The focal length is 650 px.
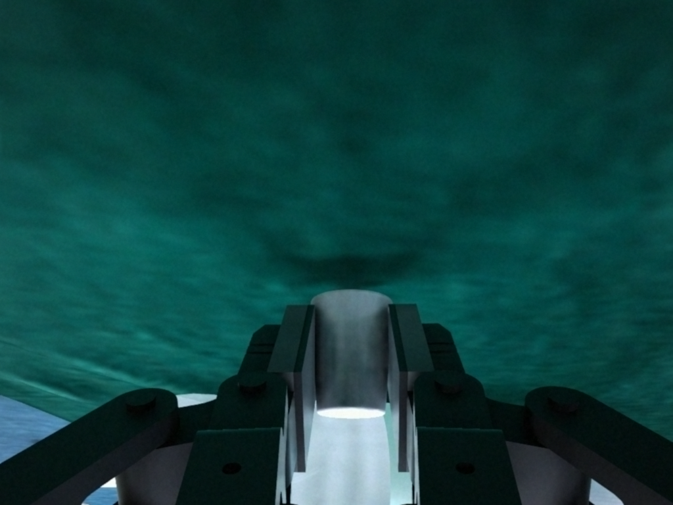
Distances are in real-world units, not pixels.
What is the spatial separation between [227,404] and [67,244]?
6.5cm

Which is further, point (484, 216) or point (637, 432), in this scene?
point (484, 216)

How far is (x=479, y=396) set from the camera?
4.32 inches

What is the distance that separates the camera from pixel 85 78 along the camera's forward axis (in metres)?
0.099

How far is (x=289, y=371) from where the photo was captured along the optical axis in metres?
0.121

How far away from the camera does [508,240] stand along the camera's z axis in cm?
14.5

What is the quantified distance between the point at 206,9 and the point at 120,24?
1.3 centimetres

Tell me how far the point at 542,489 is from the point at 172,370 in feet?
0.541

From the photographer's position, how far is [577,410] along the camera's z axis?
0.105 meters

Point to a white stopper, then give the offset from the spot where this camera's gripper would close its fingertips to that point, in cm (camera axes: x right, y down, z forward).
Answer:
[347, 354], offset (-0.1, -0.1, -0.7)

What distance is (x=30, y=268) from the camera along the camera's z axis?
0.529 ft

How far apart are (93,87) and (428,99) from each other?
0.052 metres

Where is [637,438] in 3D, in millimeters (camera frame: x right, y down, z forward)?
(45, 28, 97)

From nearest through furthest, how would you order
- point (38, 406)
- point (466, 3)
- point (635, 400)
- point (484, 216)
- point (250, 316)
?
point (466, 3) < point (484, 216) < point (250, 316) < point (635, 400) < point (38, 406)

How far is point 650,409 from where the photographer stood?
28.6cm

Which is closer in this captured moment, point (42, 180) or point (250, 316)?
point (42, 180)

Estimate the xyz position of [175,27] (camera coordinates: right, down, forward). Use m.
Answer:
(-0.022, -0.031, 0.090)

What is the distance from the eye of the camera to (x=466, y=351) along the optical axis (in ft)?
0.709
